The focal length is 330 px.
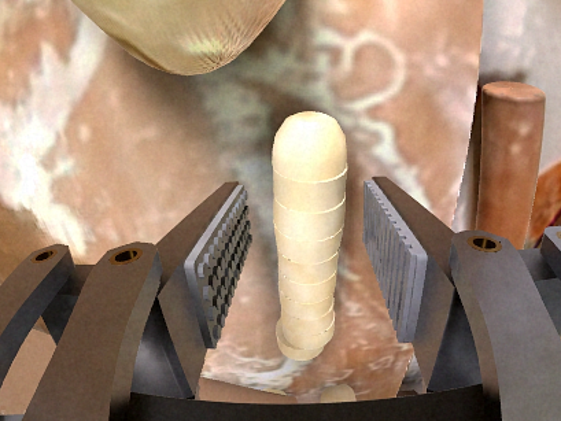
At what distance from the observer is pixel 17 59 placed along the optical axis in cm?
9.3

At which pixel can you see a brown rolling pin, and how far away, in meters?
(498, 180), 0.120 meters

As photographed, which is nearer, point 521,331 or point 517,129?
point 521,331

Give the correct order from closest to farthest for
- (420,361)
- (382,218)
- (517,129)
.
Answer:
(420,361) → (382,218) → (517,129)

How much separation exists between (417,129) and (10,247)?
8.42 inches

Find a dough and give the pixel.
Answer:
(309, 228)

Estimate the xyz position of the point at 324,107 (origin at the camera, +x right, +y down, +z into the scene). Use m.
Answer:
(0.015, -0.036, 0.109)

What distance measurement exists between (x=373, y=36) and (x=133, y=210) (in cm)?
11.5

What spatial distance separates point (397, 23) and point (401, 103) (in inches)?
1.13

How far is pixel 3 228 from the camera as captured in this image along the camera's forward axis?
5.34 inches

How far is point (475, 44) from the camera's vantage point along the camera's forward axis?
0.093m

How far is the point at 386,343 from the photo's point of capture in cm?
18.3

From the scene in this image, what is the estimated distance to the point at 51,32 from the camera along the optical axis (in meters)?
0.089

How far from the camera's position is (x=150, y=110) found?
0.356 feet

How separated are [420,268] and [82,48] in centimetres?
12.6

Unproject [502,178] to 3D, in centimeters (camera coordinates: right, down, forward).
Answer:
(9.5, -1.5, 11.8)

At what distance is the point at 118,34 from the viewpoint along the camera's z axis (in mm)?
70

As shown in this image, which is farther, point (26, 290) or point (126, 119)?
point (126, 119)

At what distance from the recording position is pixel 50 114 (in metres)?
0.106
